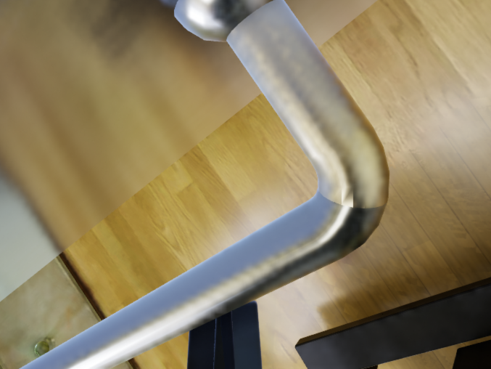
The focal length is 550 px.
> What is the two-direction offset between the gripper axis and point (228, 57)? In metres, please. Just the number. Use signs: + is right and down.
[0.001, -0.046]
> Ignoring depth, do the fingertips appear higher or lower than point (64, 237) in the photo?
lower
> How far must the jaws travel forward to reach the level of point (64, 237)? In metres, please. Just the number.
0.099
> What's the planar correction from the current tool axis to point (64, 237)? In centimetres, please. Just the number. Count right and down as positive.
[-5.8, 4.1]
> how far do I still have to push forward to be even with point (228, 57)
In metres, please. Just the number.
0.023
